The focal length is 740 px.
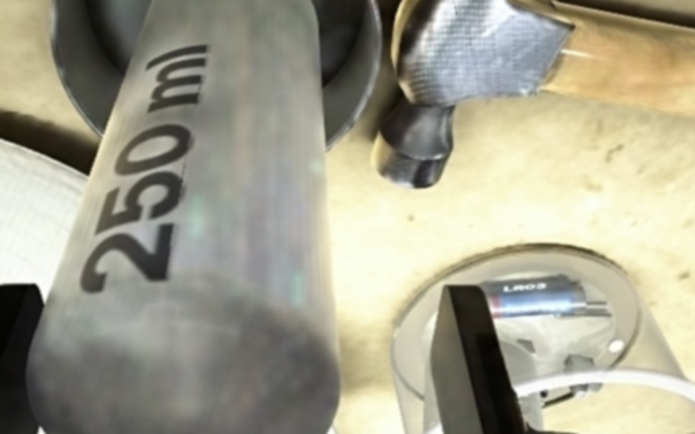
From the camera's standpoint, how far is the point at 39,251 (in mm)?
238

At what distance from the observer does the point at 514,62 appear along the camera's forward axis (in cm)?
21.3

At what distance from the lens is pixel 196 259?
0.107 m

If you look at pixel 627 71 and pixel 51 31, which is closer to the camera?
pixel 51 31

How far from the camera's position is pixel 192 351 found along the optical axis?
101 mm

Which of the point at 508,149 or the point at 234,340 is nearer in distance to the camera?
the point at 234,340

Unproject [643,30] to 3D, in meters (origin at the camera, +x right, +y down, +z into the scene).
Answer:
(0.084, -0.053, 0.216)

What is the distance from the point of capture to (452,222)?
0.280m

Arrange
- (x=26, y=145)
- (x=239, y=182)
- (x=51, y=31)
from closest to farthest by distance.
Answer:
(x=239, y=182) < (x=51, y=31) < (x=26, y=145)

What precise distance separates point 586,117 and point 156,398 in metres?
0.195

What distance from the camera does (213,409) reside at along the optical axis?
10.2cm

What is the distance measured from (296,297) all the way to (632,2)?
167 mm

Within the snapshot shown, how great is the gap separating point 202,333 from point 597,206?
211mm

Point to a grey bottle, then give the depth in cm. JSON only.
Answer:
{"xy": [214, 345], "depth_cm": 10.2}

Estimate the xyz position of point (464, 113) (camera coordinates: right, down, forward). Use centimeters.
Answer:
(3.9, -3.5, 24.9)

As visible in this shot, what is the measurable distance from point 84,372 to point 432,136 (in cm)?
14.7

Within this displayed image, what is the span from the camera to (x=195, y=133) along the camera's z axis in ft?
0.432

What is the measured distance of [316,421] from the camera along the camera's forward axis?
115 mm
